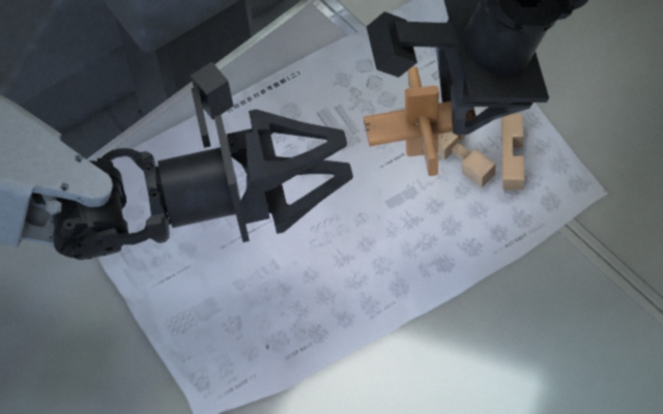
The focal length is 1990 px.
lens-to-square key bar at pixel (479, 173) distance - 1.8 m
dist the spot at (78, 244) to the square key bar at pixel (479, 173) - 0.4 m
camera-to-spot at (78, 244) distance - 1.6 m
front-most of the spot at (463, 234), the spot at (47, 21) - the spot at (463, 234)
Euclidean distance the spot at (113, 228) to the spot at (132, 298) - 0.2 m
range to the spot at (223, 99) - 1.7 m
